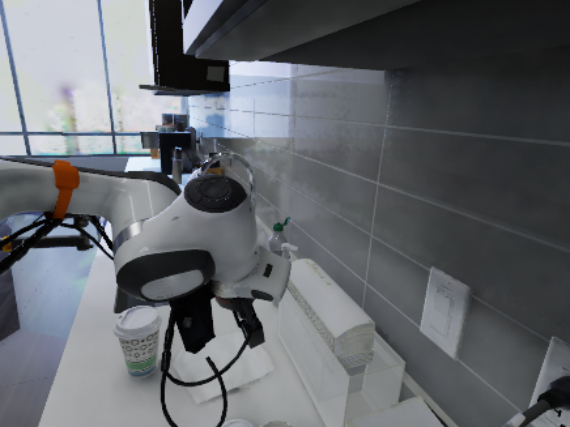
Operator: Could you estimate how far the point at (459, 255) is from the camera? A rough figure will do. Answer in a sentence.
Robot: The picture puts the point at (459, 255) at a depth of 18 inches.
Operator: Distance of the folded paper towels at pixel (310, 276) from the lens? A rough figure will do. Answer in a sentence.
Robot: The folded paper towels at pixel (310, 276) sit 27 inches from the camera.
Operator: how far is it the lidded paper cup at pixel (147, 347) to the point at (532, 425)
A rough figure will do. Answer in a sentence.
Robot: The direct distance between the lidded paper cup at pixel (147, 347) and the point at (532, 425) works out to 24 inches.
Operator: Farther one, the point at (374, 304) or the point at (402, 251)? Answer in a sentence.
Robot: Comparing the point at (402, 251) and the point at (374, 304), the more distant object is the point at (374, 304).
Operator: Can you see whether the lidded paper cup at pixel (147, 347) or the point at (405, 256) is farther from the camera? Answer in a sentence.
Robot: Ranking the lidded paper cup at pixel (147, 347) and the point at (405, 256) by depth, the farther comes out as the lidded paper cup at pixel (147, 347).
Operator: For this image, is the camera closer to the point at (140, 406) or not, when compared with the point at (519, 158)? Write 1 for yes and 0 for no.
Robot: 0
